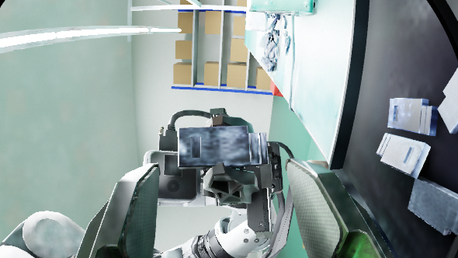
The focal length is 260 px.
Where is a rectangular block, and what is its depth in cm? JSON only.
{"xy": [225, 148], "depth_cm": 11.8}
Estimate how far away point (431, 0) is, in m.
0.01
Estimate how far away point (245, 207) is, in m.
0.18
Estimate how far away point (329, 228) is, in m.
0.07
